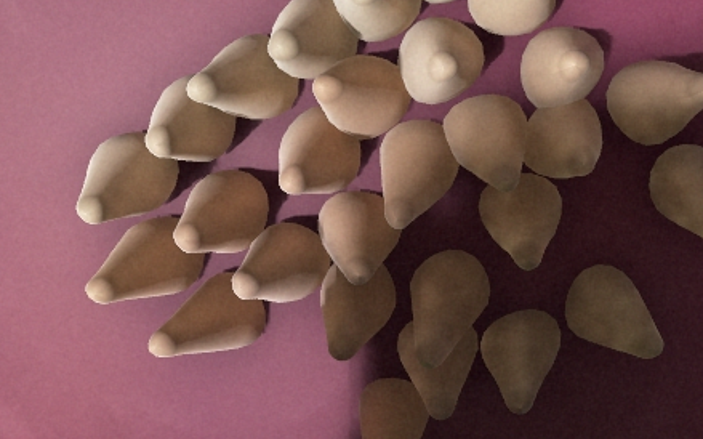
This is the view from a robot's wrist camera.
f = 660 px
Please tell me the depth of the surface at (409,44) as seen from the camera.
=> 13.8 centimetres
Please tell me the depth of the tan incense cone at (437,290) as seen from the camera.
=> 14.0 centimetres
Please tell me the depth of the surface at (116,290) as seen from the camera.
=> 12.6 centimetres
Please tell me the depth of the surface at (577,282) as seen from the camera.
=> 15.2 centimetres
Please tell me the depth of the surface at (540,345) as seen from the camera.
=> 14.3 centimetres
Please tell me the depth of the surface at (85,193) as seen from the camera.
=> 12.5 centimetres
